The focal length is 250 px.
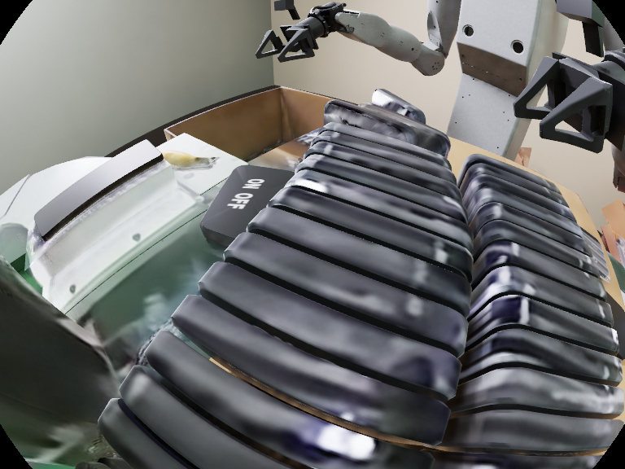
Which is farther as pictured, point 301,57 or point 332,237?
point 301,57

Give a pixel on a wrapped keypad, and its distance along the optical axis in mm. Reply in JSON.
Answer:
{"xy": [234, 352], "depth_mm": 57}

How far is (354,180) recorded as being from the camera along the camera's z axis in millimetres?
108

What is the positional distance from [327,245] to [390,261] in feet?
0.068

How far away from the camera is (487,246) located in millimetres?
93

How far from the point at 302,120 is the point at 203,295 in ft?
2.550

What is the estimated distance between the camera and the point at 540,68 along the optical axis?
0.125m

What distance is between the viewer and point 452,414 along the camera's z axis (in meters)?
0.068

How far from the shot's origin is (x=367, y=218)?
0.090 meters

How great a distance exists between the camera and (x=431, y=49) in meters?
0.620

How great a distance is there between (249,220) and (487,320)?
15.0 cm

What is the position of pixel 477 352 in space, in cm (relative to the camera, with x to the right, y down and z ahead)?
(5.9, 4.2, 7.0)

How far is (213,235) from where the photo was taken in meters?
0.162

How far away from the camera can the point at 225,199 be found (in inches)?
7.28

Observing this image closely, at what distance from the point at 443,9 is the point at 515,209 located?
79.5 cm

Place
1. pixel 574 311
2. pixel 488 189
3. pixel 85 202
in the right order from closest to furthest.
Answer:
pixel 574 311 → pixel 488 189 → pixel 85 202

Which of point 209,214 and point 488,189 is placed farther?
point 209,214

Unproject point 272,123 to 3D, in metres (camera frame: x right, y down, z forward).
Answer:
(-0.137, -0.378, 0.793)
